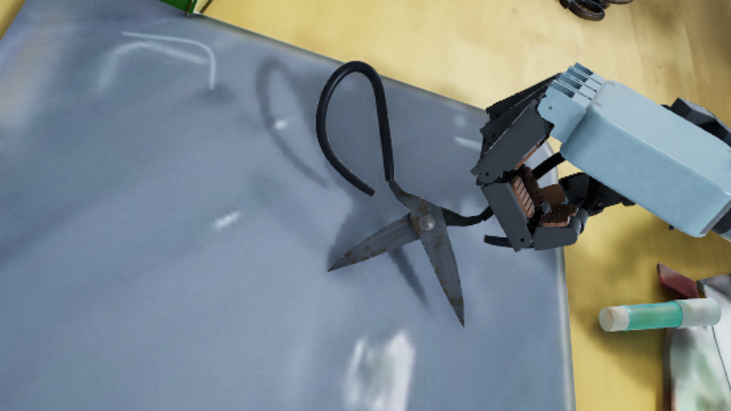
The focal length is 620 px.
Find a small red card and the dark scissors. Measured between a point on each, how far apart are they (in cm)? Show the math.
Small red card: at (678, 288), depth ≈ 52.8 cm
Dark scissors: at (612, 0), depth ≈ 68.2 cm
Difference across the image ≈ 31.1 cm
Depth difference = 68.2 - 52.8 = 15.4 cm
Total distance = sqrt(difference across the image^2 + depth difference^2) = sqrt(31.1^2 + 15.4^2) = 34.7 cm
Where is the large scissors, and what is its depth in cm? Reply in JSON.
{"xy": [396, 235], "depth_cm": 41.5}
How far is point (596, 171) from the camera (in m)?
0.33
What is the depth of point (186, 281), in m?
0.38
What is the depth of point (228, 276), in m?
0.39
